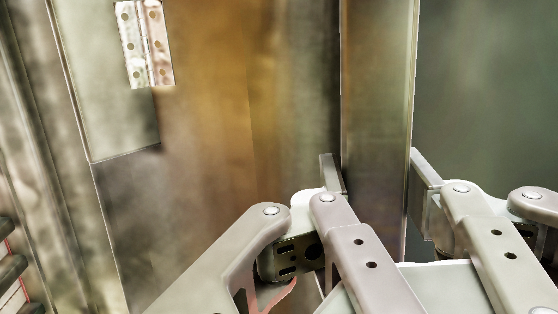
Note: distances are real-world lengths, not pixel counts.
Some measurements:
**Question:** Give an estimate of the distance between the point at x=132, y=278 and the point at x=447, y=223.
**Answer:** 221 mm.

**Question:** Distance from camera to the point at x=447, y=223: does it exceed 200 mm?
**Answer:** No.

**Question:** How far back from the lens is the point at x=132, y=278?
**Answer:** 273 mm.

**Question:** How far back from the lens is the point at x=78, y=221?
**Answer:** 274 mm.

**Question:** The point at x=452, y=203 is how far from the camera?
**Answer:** 117 mm.

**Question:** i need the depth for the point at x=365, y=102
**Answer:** 137 mm.

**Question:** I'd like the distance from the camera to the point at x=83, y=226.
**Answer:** 276 mm.

